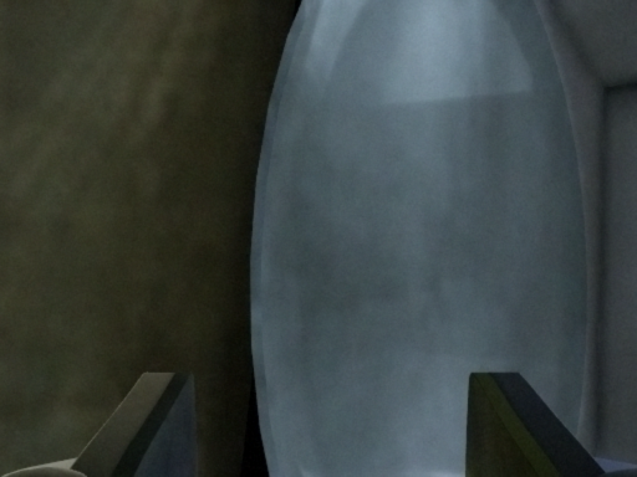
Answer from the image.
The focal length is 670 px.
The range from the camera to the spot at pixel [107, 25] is 17 cm.
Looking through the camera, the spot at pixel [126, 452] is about 7 cm away.
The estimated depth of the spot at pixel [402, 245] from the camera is 19 cm.
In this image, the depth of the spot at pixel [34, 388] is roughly 15 cm.
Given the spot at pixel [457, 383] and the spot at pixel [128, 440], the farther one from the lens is the spot at pixel [457, 383].
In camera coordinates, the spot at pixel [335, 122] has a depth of 16 cm.
